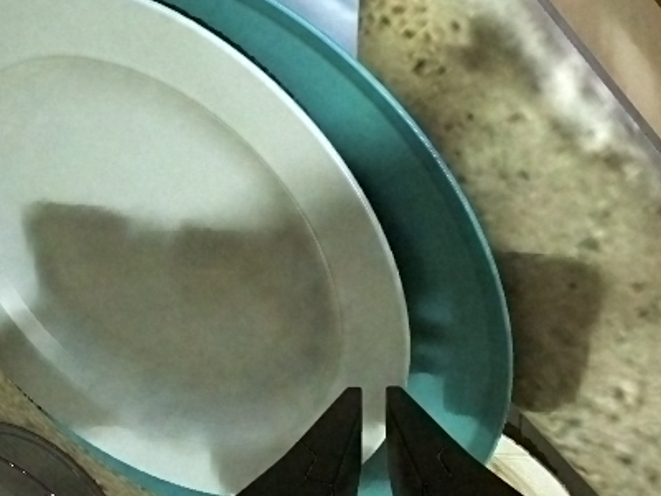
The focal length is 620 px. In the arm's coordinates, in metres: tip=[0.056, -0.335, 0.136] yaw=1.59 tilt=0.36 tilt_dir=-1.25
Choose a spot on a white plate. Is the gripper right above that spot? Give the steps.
White plate: pixel (229, 238)
Spot straight below the gripper: (425, 285)
Error right in the image: about -0.074 m
Error up in the image: about 0.003 m
Image right, in the arm's axes = (cos(yaw), sin(yaw)) = (cos(1.59), sin(1.59)) = (-0.019, 1.000)
Image up, in the arm's axes = (-sin(yaw), cos(yaw)) = (-1.000, -0.019)
Move = error right * image right + error up * image up = -0.074 * (-0.019, 1.000) + 0.003 * (-1.000, -0.019) = (-0.002, -0.074) m
Target = tip + move = (0.056, -0.335) + (-0.002, -0.074) = (0.054, -0.409) m
Distance to move = sqrt((-0.002)^2 + (-0.074)^2) = 0.074 m
Lined up (within 0.02 m)? 0.074 >= 0.02, so no
